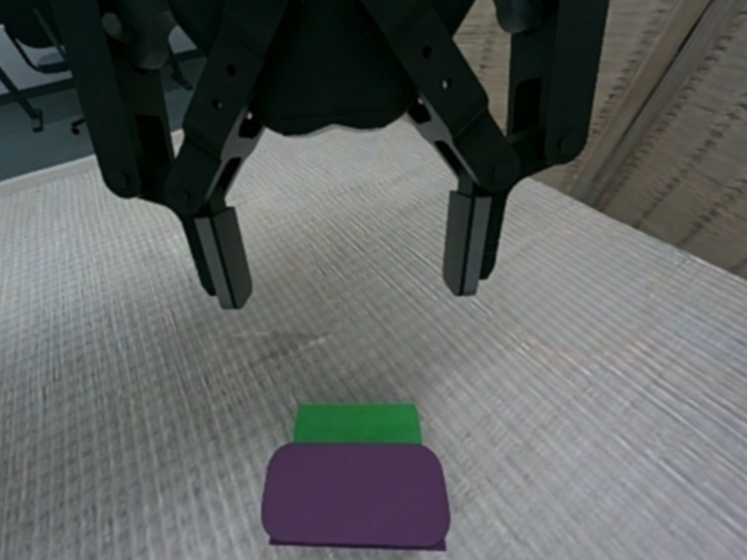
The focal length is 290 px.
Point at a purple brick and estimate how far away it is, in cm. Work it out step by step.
Pixel: (380, 487)
Edge pixels: (263, 496), (447, 496)
Size in the image = 447 − 263 = 184 px
Actual size ≈ 6.0 cm
Depth = focal length × actual size ÷ size in the image = 290 × 6.0 ÷ 184 = 9.5 cm
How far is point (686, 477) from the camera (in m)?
0.15
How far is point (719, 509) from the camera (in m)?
0.14
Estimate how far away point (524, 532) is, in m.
0.14
